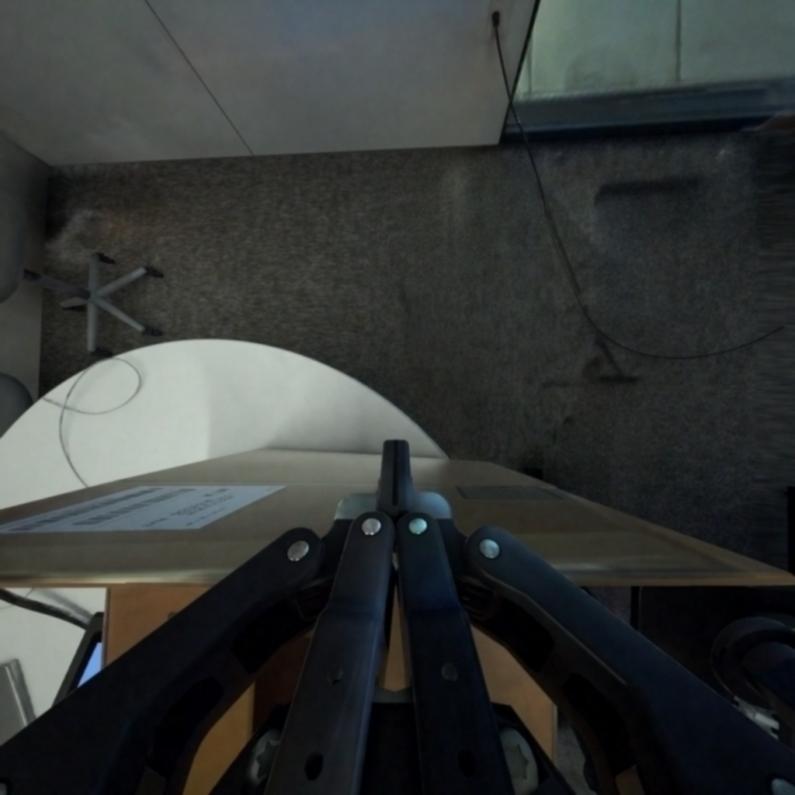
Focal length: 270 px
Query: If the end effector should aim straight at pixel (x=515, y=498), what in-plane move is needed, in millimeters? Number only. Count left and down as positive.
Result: (-91, 88)
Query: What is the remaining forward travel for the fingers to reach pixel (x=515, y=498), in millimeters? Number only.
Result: 54
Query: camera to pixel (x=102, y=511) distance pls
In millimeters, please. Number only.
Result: 201
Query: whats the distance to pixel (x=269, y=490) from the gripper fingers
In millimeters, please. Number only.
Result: 182
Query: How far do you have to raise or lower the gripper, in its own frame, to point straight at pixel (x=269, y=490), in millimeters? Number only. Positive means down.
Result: 113
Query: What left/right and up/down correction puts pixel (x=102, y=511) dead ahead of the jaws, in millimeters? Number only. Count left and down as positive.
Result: (219, 91)
